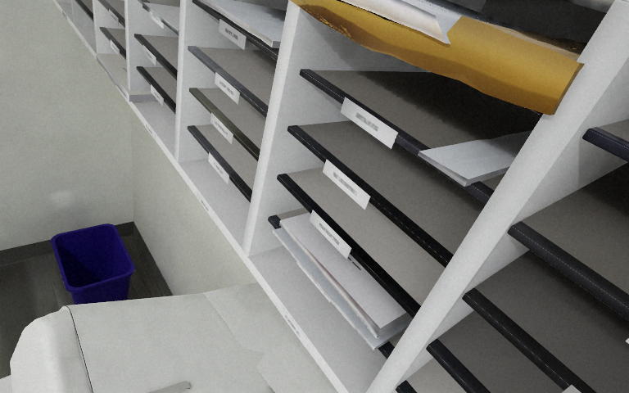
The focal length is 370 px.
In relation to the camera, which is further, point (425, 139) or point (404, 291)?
point (404, 291)

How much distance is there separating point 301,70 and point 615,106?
254 mm

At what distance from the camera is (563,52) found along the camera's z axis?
19.6cm

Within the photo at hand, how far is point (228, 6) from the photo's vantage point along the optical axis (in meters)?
0.459

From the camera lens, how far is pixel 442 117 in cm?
36.6

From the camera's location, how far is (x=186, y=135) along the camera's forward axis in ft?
2.049

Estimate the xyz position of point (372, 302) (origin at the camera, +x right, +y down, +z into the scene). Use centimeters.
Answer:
(5.6, 10.4, 36.7)

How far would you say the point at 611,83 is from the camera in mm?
180

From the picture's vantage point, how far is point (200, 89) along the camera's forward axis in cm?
58.5

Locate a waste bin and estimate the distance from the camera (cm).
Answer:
(120,267), 184.3 cm

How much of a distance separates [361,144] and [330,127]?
4.4cm

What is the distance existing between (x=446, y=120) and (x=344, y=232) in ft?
0.489

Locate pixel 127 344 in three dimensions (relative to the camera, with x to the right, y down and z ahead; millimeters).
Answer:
(-241, 191, 483)

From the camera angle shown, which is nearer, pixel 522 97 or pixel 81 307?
pixel 522 97

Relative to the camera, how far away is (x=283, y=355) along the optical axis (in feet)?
2.045

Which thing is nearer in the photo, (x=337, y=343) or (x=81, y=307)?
(x=337, y=343)

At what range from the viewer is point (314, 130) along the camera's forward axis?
0.419m

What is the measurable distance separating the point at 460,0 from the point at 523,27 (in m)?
0.087
